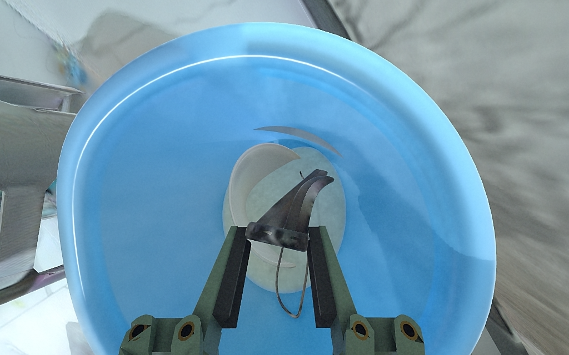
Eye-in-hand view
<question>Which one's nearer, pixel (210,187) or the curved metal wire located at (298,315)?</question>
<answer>curved metal wire located at (298,315)</answer>
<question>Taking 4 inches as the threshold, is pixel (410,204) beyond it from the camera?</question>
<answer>Yes.</answer>
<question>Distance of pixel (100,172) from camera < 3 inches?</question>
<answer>No.</answer>
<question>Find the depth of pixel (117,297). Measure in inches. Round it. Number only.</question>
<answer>6</answer>
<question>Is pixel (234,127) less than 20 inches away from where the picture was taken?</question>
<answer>Yes.</answer>
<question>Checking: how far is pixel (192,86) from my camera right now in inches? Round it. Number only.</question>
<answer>5</answer>
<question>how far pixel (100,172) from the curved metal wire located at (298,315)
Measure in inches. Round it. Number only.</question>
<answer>10</answer>
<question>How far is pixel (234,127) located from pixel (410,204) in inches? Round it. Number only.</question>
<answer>9</answer>
